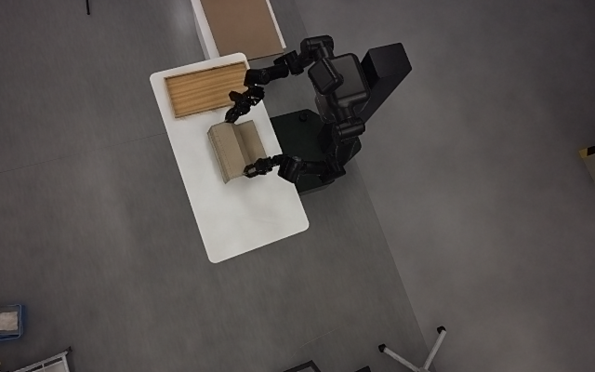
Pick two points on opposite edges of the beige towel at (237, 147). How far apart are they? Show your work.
Actual size ≈ 28.6 cm
Edge pixels: (214, 156), (260, 139)
Size in the image = sqrt((260 - 214)^2 + (156 - 139)^2) = 49 px
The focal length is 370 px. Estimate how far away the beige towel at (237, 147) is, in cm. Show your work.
Distance from the camera = focal length * actual size / size in the image = 370 * 28.6 / 49 = 216.0 cm
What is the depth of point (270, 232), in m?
2.119
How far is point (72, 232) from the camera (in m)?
2.702
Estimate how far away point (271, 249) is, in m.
2.882
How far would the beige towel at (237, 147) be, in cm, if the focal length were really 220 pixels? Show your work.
Distance from the camera = focal length * actual size / size in the image = 220 * 28.6 / 49 = 128.4 cm
